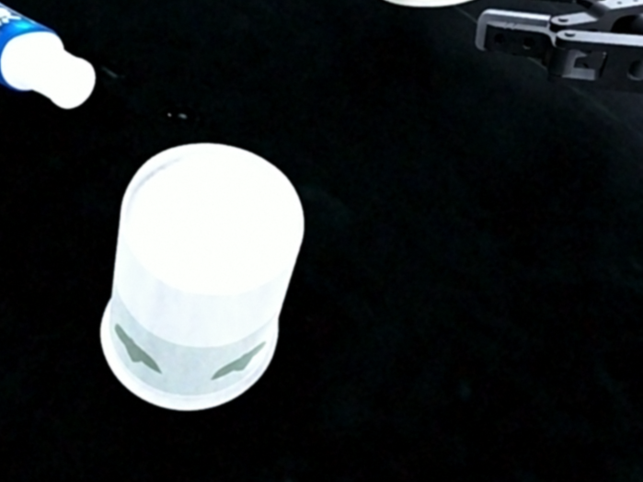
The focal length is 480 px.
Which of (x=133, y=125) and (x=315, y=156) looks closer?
(x=133, y=125)

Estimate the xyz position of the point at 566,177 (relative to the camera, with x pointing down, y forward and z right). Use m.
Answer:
(-0.047, 0.346, 0.180)

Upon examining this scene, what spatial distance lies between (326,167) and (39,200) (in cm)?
15.1

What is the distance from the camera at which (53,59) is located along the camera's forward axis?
0.227 metres

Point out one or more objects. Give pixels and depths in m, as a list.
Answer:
- white round tin (413, 0): 0.287 m

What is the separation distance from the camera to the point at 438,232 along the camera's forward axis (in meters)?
0.284

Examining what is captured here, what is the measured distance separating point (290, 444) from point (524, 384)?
0.125m

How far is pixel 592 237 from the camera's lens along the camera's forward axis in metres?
0.320

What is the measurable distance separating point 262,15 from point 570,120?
26.4cm

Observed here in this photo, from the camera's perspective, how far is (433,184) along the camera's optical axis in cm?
30.4

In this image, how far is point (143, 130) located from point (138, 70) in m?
0.048

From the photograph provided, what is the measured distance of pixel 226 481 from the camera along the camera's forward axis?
190mm

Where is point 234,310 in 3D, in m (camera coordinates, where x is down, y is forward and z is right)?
(0.020, 0.140, -0.025)

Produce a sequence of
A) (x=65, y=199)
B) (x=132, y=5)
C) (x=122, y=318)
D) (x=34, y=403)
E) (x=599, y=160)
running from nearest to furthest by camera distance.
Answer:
(x=122, y=318) < (x=34, y=403) < (x=65, y=199) < (x=132, y=5) < (x=599, y=160)

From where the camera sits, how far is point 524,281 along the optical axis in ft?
0.930

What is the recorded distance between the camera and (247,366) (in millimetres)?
192

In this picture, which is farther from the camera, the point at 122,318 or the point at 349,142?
the point at 349,142

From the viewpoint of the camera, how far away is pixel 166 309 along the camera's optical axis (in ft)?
0.455
